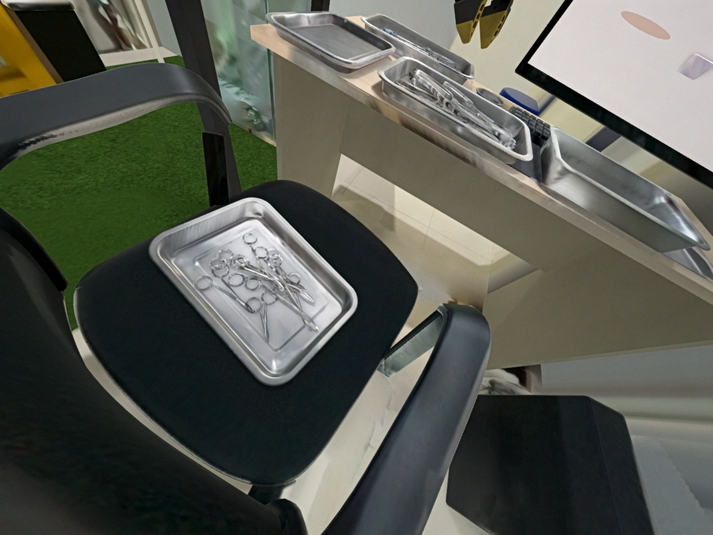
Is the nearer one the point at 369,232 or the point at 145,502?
the point at 145,502

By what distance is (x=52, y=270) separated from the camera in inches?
11.69

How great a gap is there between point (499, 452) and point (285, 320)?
77.2 centimetres

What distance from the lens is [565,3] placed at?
1.376ft

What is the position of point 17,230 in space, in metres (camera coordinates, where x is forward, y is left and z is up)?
(0.252, 0.406, 0.044)

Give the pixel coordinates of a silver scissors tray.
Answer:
(198, 237)

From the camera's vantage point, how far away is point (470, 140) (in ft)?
1.244

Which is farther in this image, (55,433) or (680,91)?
(680,91)

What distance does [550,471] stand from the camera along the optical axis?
51.2 centimetres

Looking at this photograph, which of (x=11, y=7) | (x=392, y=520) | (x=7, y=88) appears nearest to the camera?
(x=392, y=520)

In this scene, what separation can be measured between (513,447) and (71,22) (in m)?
2.439

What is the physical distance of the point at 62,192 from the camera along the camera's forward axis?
866 millimetres

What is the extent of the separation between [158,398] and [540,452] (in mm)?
847

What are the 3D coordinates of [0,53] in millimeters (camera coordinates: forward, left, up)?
(859, 1450, 872)

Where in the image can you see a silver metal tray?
(338, 36)

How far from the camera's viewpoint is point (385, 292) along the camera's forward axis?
479 mm

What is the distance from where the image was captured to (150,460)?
15.6cm

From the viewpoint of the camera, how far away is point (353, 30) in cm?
51.0

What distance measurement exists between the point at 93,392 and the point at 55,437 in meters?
0.068
